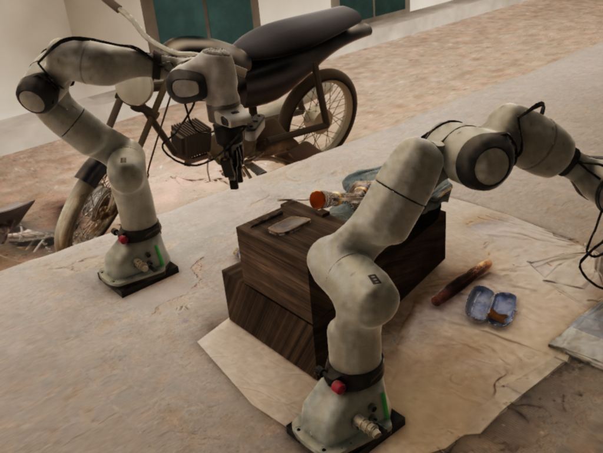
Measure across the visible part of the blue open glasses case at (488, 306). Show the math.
True size ≈ 12.5 cm
Edge pixels: (467, 301), (514, 313)
Size in the image = √((514 − 467)² + (313 − 301)²) = 49 px
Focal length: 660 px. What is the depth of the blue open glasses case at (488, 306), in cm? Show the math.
Distance = focal length × true size / size in the image = 660 × 12.5 / 49 = 168.4 cm
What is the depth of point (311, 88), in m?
3.393
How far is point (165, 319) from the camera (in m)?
1.878
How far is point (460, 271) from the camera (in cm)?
196.8
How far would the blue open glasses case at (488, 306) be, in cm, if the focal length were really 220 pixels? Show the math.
Distance = focal length × true size / size in the image = 220 × 12.5 / 49 = 56.1 cm
